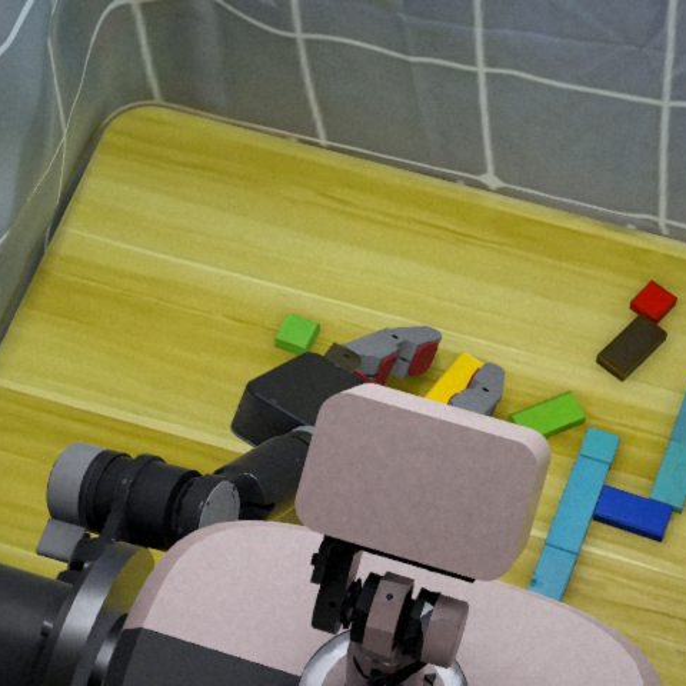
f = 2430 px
width across the long light blue block at x=575, y=529 (centimeters): 3
the dark blue flat block at x=646, y=513 width (real) (centimeters): 3
longest extent of the dark blue flat block at x=646, y=513 (centimeters): 6
